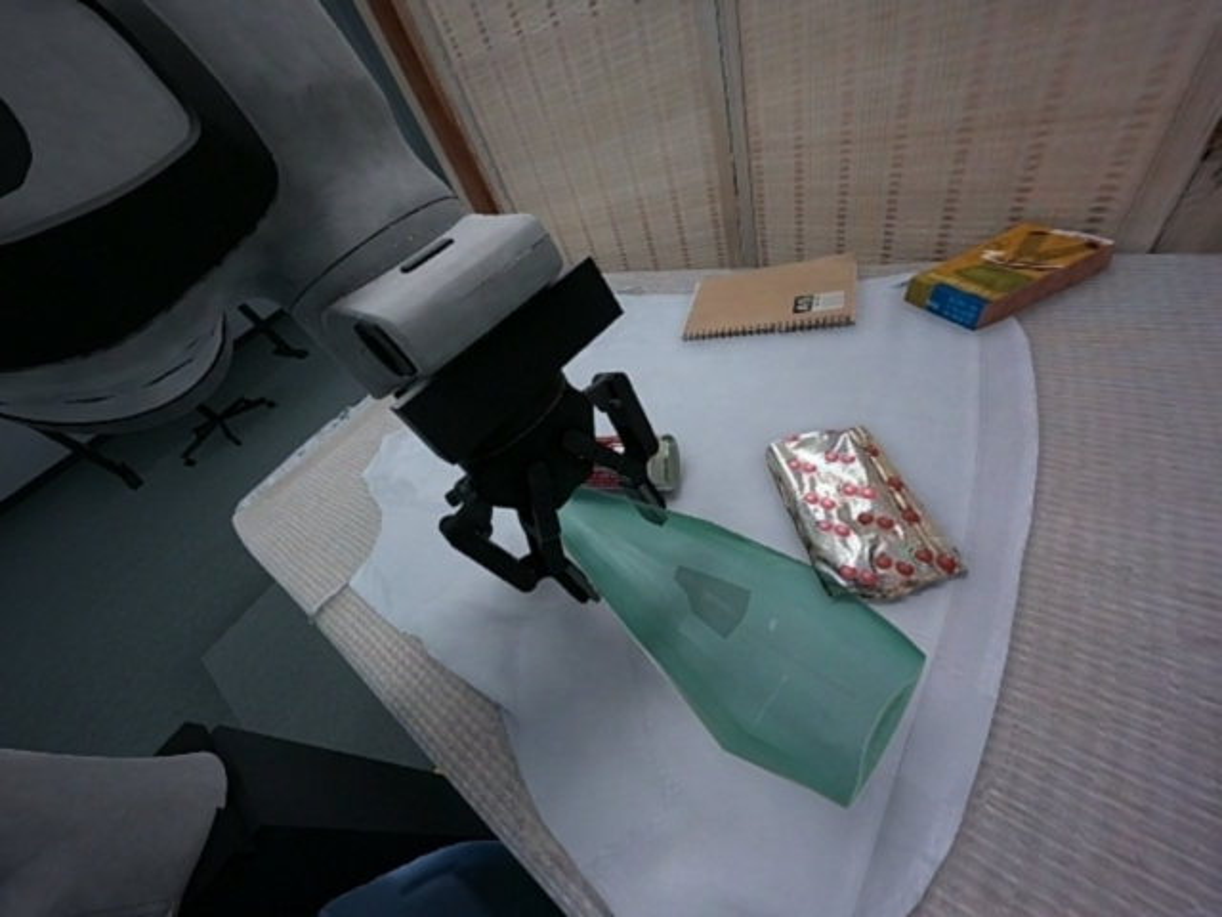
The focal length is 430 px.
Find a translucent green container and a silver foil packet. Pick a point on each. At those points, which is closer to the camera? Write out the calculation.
Translucent green container: pixel (827, 709), depth ≈ 16.0 cm
Silver foil packet: pixel (854, 514), depth ≈ 33.1 cm
Comparison: 16.0 < 33.1
Closer to the camera: translucent green container
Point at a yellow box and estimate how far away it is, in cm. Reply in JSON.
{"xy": [967, 287], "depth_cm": 43.4}
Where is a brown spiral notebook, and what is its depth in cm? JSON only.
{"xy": [741, 310], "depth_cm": 57.3}
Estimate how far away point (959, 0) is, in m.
0.412
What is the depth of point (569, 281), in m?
0.160
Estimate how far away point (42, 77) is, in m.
0.096
